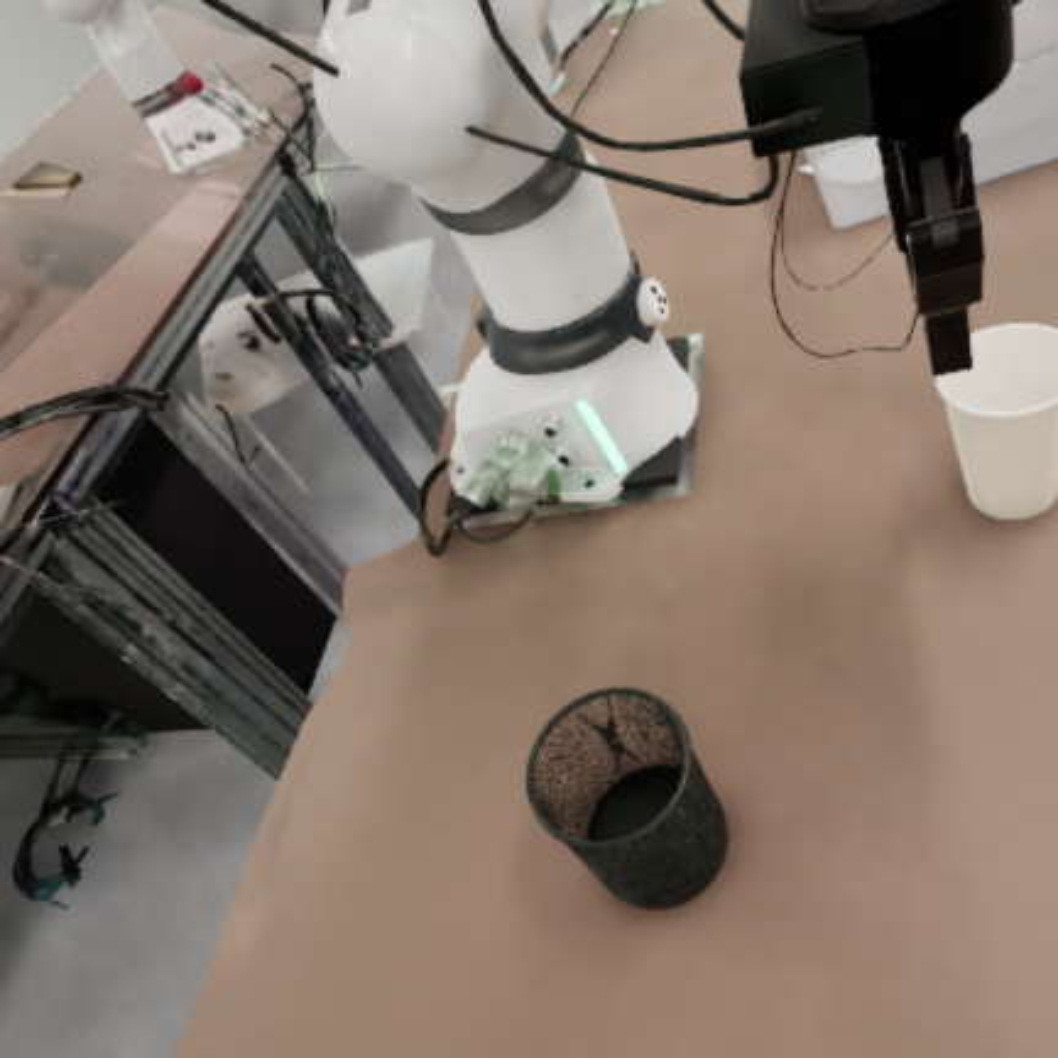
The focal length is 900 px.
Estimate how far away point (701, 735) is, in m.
0.562
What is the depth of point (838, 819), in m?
0.497
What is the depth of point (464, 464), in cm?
79.5
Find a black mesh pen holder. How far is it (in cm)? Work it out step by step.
Pixel: (628, 829)
Edges: (554, 715), (715, 876)
Apparent size = sqrt((715 - 554)^2 + (876 - 715)^2) = 228 px
Actual size: about 12.4 cm
Distance = focal length * actual size / apparent size = 900 * 12.4 / 228 = 48.9 cm
